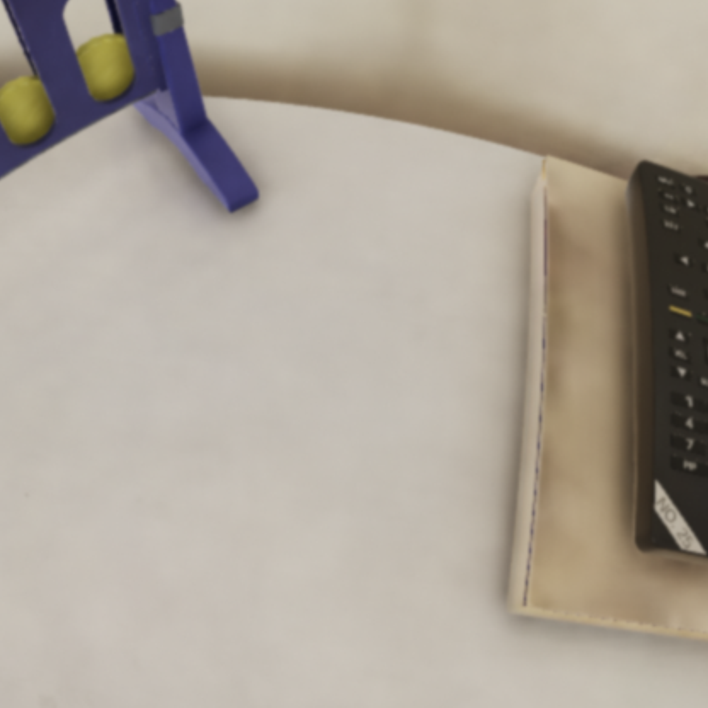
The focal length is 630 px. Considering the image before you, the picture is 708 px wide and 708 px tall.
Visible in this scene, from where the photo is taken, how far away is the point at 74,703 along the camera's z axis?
177 mm

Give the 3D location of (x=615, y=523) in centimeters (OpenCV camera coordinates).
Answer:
(8.8, 5.2, 19.2)

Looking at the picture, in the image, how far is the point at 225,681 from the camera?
185mm

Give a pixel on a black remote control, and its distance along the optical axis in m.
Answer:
(700, 228), 0.223 m

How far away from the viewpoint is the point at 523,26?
11.47 inches

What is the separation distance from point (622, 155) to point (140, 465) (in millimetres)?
314

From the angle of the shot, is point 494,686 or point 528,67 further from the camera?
point 528,67

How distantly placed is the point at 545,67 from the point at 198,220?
199 mm

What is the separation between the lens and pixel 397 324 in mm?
251

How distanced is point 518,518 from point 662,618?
0.063 meters

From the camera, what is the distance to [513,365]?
247 millimetres

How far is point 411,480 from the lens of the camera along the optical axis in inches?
8.74

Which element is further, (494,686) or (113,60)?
(113,60)

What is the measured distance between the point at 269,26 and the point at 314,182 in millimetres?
124

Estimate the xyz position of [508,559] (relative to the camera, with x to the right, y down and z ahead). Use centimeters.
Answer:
(5.6, 7.2, 21.2)

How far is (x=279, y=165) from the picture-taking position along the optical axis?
0.286 m

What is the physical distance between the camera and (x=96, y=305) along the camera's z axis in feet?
0.813

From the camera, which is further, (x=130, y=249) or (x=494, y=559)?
(x=130, y=249)
